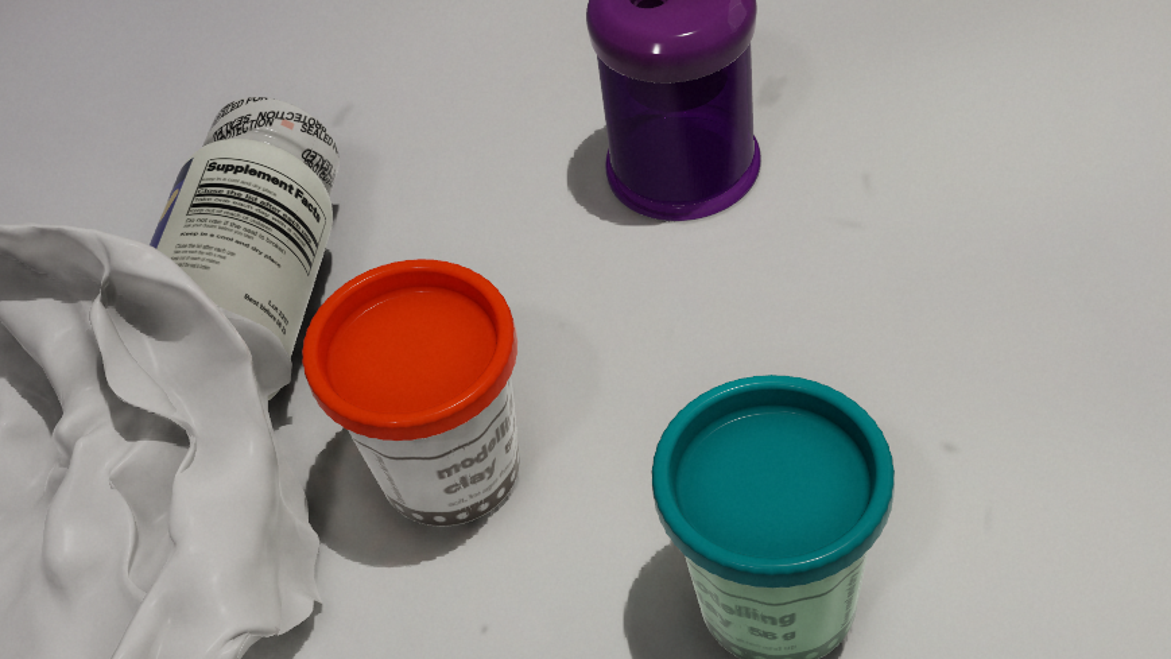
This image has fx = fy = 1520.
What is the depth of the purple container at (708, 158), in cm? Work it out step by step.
Real size ≈ 4.1 cm
Opposite edges: (607, 140), (753, 129)
Apparent size = √((753 − 607)² + (140 − 129)²) = 146 px
Distance from the camera = focal length × real size ÷ apparent size = 1520 × 4.1 ÷ 146 = 42.7 cm
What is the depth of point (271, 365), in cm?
40.2
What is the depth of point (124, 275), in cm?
37.1
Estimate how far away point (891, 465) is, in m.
0.317
